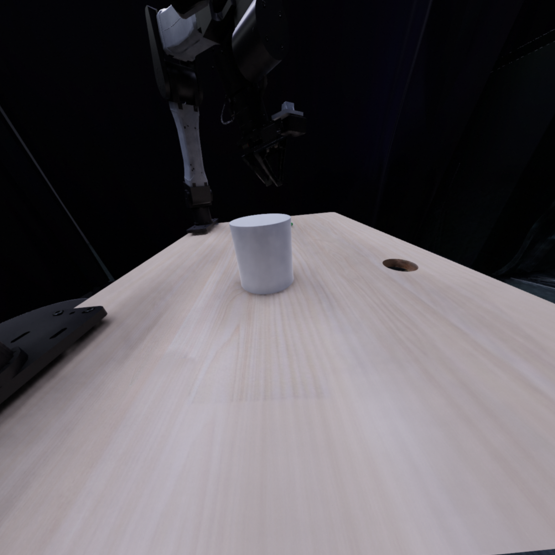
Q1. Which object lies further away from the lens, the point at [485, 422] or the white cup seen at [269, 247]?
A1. the white cup seen at [269, 247]

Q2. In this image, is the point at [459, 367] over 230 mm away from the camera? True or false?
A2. false

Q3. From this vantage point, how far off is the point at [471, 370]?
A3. around 133 mm

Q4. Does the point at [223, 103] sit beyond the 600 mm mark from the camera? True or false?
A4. true

